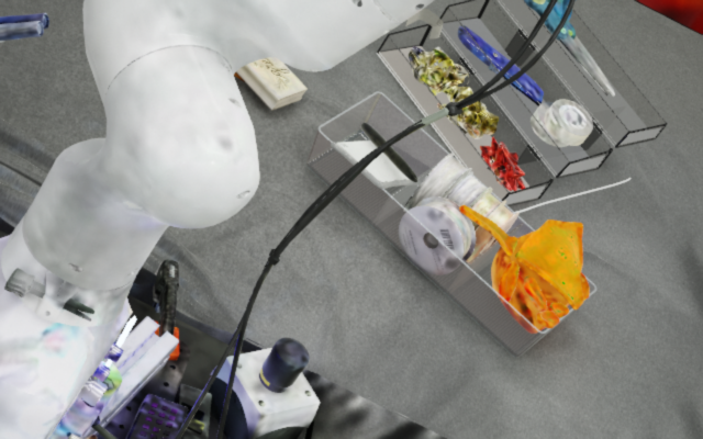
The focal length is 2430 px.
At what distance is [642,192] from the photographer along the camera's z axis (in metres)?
2.903

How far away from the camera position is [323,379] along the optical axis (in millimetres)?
2447

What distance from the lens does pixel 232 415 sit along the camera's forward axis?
231.4 cm

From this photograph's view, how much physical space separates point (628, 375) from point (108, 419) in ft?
2.235

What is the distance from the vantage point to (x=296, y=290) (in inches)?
99.03

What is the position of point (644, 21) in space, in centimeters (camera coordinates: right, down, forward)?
(38.2, -25.9, 316.9)

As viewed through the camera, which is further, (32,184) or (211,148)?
(32,184)

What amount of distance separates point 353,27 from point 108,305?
0.360 m

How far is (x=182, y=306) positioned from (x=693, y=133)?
2.892ft

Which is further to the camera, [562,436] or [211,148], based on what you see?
[562,436]

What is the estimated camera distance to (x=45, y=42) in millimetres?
2605

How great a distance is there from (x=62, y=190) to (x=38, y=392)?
0.588 feet

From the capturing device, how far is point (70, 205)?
6.668 feet

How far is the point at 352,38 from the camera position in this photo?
6.345 feet

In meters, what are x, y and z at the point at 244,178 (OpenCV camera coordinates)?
(-0.085, -0.033, 1.925)

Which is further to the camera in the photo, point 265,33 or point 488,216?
point 488,216

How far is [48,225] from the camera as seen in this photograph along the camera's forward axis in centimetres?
206.0
